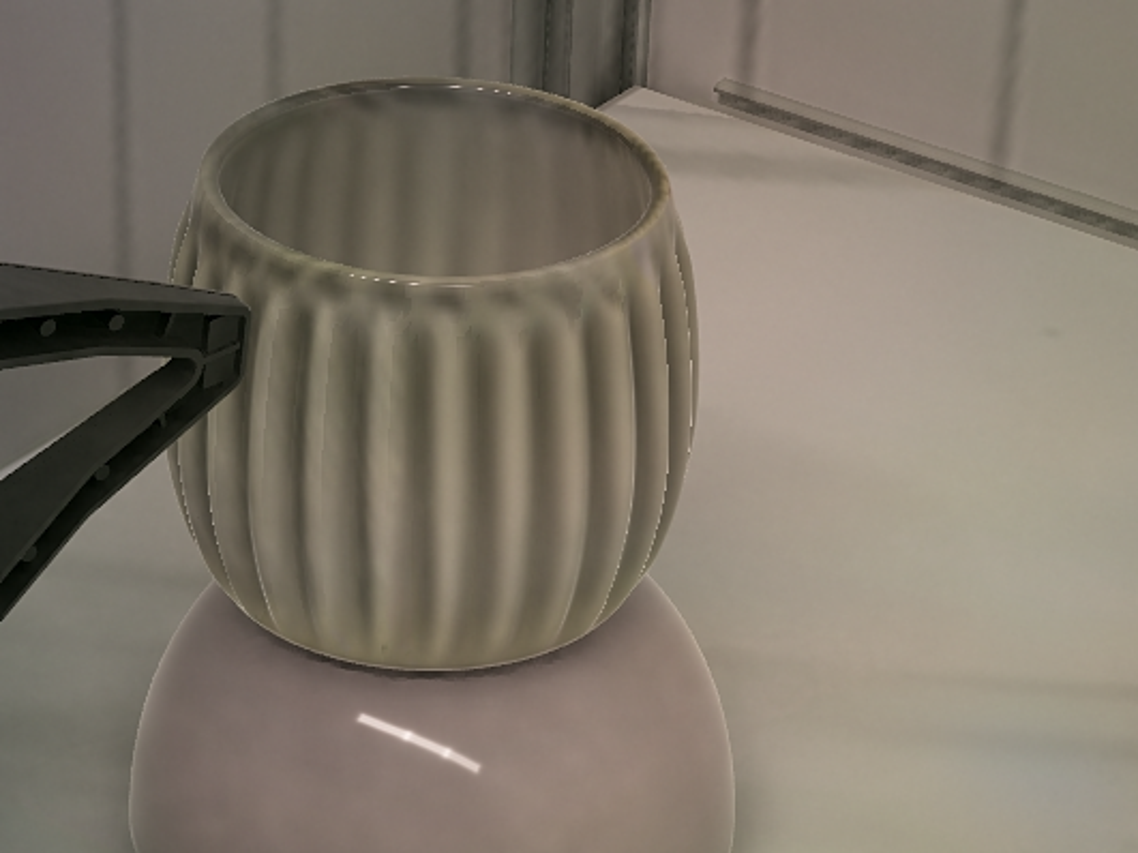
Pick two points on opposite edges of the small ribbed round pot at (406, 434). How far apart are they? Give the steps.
True span ≈ 11.1 cm
Edge pixels: (431, 77), (431, 670)
Apparent span = 670 - 77 = 593 px
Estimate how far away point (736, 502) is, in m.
0.895
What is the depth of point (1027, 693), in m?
0.837
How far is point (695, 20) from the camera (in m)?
1.103
